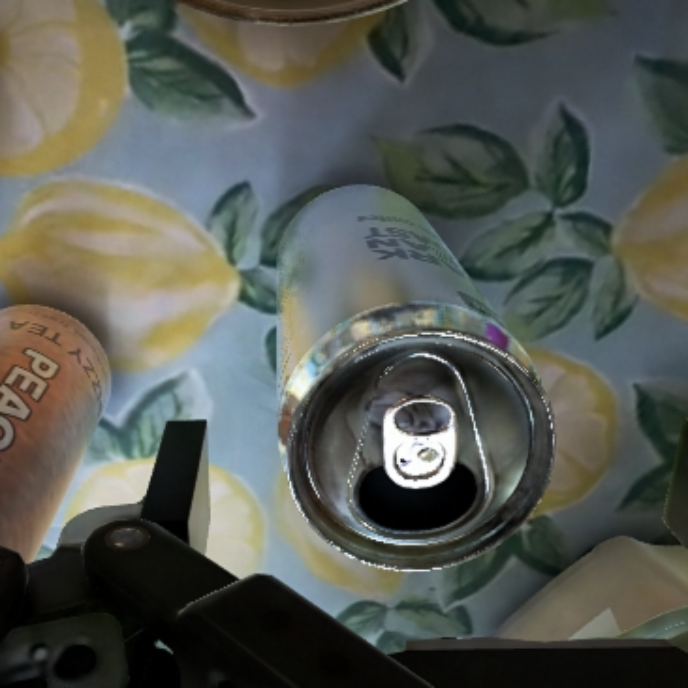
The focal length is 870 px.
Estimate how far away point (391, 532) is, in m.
0.184
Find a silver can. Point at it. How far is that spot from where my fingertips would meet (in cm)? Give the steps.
Where the fingertips would meet: pixel (430, 435), depth ≈ 17.2 cm
Silver can: pixel (365, 350), depth ≈ 17.0 cm
Ahead = object depth − fingertip depth = 17.0 − 17.2 = -0.2 cm
Right of the fingertips ≈ -1.3 cm
Down from the fingertips ≈ -1.7 cm
Straight-line distance = √(ahead² + right² + down²) = √((-0.2)² + (-1.3)² + (-1.7)²) = 2.1 cm
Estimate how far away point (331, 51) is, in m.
0.286
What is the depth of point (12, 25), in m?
0.283
